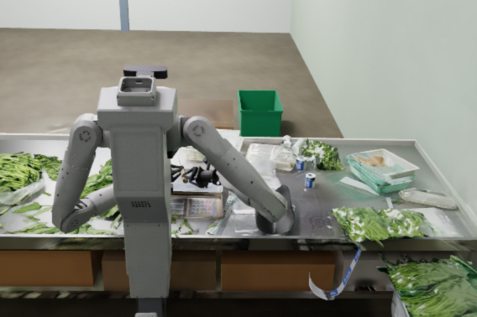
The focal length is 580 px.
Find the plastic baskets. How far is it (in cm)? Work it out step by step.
Position in the image: (388, 166)
Endpoints: (350, 154), (407, 185)
Size in the image = √((407 − 350)² + (185 − 154)²) = 65 px
True size ≈ 36.3 cm
Depth = focal length × true size / size in the image = 580 × 36.3 / 65 = 323.9 cm
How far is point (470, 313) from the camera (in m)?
2.410
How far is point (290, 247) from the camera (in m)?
2.713
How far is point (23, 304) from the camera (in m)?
3.381
